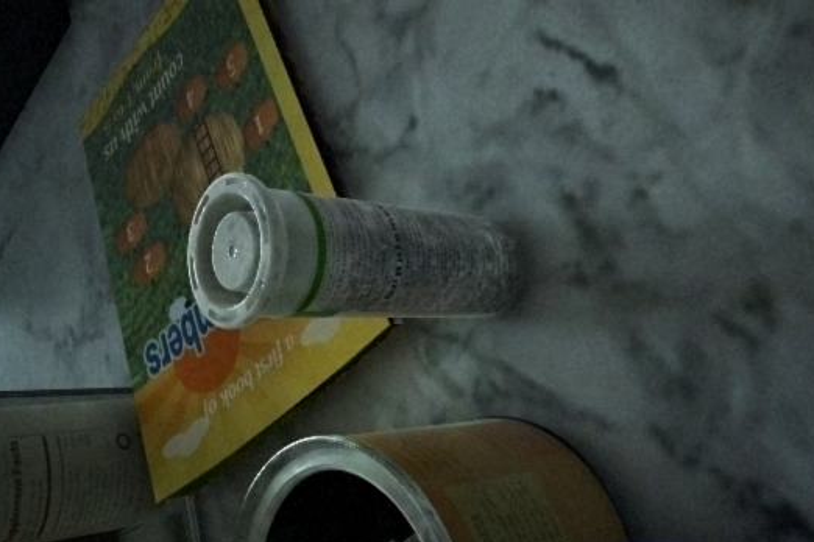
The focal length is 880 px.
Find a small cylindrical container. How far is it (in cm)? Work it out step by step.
Location: (429, 276)
Edges: (389, 317), (398, 205)
Apparent size = √((398 − 389)² + (317 − 205)²) = 112 px
Actual size ≈ 2.8 cm
Distance = focal length × actual size ÷ apparent size = 880 × 2.8 ÷ 112 = 22.0 cm
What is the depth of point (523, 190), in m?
0.245
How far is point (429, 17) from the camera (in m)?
0.273
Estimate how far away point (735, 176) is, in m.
0.201
